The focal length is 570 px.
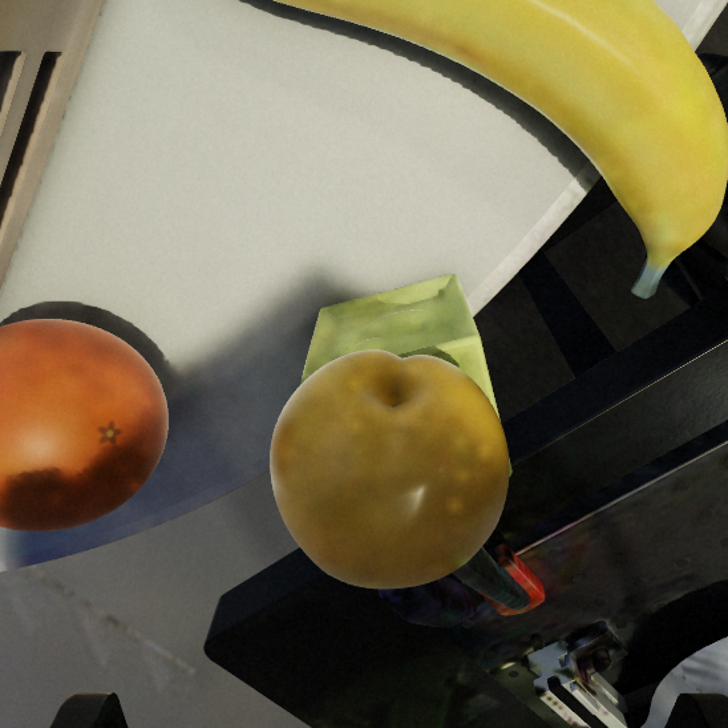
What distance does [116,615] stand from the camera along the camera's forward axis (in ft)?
3.062

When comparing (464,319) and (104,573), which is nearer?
(464,319)

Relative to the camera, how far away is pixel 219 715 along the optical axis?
97.4 cm

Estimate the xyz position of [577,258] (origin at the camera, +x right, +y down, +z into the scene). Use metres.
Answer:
(0.491, -0.243, 1.288)

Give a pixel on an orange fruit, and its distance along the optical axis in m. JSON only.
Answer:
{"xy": [79, 412], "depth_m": 0.171}

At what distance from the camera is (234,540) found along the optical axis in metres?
1.244

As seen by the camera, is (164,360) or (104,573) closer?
(164,360)

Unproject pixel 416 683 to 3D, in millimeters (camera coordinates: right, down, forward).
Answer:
(36, 221, 392)

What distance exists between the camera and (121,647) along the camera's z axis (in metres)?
0.909

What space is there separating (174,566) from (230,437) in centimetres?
95.2

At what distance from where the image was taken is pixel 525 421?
0.314 metres

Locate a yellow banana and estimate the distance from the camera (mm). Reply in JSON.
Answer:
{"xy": [606, 77], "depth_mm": 138}

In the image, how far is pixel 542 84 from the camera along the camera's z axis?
14.5cm

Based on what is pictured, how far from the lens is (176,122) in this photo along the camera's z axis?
0.186 meters

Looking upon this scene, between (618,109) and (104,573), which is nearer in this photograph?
(618,109)

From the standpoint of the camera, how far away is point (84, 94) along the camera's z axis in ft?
0.599

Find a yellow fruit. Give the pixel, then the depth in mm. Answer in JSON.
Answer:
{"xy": [389, 429], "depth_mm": 125}

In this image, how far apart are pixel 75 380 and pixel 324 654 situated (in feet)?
0.939

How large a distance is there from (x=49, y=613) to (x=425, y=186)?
926 millimetres

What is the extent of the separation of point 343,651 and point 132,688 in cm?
68.5
